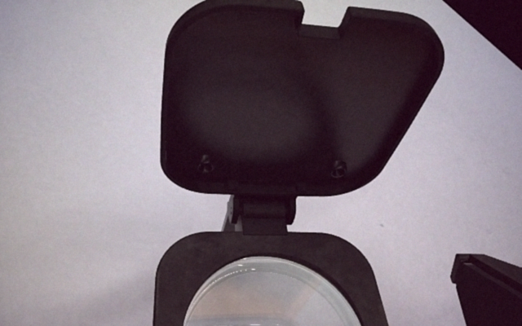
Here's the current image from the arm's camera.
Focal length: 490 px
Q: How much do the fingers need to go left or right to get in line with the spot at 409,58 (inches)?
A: Looks like 2 in right.
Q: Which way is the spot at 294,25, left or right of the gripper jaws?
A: Going by the photo, right.
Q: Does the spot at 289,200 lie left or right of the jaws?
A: Right, no doubt.
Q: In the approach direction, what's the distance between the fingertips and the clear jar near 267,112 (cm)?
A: 7 cm ahead.
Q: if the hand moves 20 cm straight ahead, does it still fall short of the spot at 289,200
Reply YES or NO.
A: NO
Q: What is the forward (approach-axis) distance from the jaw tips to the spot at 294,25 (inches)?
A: 2 in or so.
